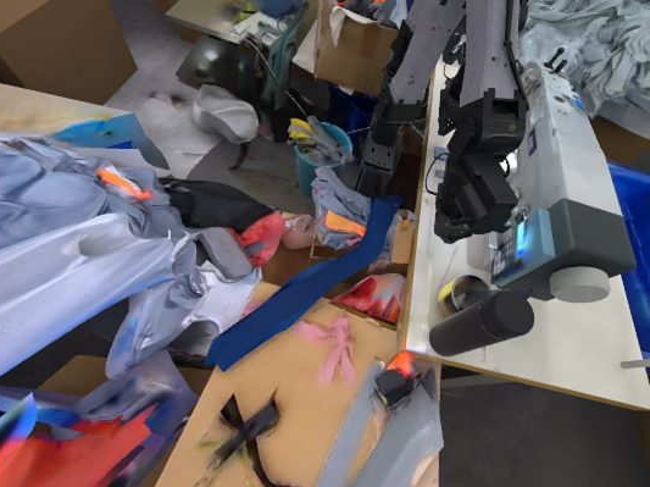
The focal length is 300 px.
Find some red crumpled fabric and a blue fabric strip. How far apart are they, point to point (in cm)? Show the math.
Red crumpled fabric: at (375, 298), depth ≈ 64.5 cm
Blue fabric strip: at (333, 276), depth ≈ 60.3 cm
Difference in the image plane ≈ 10.0 cm
Depth difference = 64.5 − 60.3 = 4.2 cm
Distance = √(difference in the image plane² + depth difference²) = √(10.0² + 4.2²) = 10.8 cm
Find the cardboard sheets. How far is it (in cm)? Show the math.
Position in the image: (312, 376)
Opposite edges: (212, 372), (370, 453)
Size in pixels = √((370 − 212)² + (453 − 372)²) = 178 px
Actual size ≈ 28.7 cm
Distance from the camera = focal length × actual size ÷ size in pixels = 300 × 28.7 ÷ 178 = 48.4 cm
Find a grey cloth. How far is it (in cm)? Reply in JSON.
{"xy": [411, 436], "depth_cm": 48.6}
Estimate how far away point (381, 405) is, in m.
0.525
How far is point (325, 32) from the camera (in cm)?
108.7
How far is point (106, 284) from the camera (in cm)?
40.4
